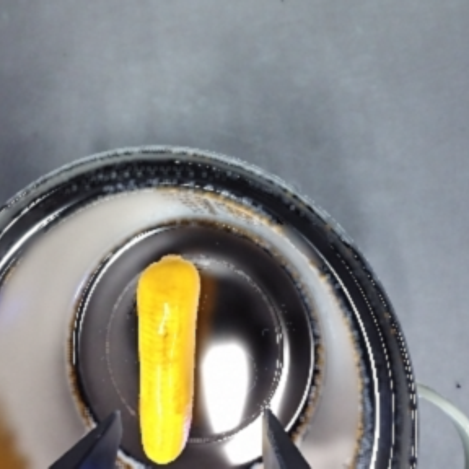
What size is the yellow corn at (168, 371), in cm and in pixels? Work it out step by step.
Real size ≈ 12.6 cm
Endpoints: (168, 256), (168, 462)
Size in the image = 462 − 256 = 206 px
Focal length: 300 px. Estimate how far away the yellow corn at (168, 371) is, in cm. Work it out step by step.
Depth = focal length × real size / size in the image = 300 × 12.6 / 206 = 18.3 cm
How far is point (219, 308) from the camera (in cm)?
22.0
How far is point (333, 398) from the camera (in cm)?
18.0
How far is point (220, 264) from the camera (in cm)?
22.5
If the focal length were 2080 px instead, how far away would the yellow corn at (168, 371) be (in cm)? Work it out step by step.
Depth = focal length × real size / size in the image = 2080 × 12.6 / 206 = 127.2 cm
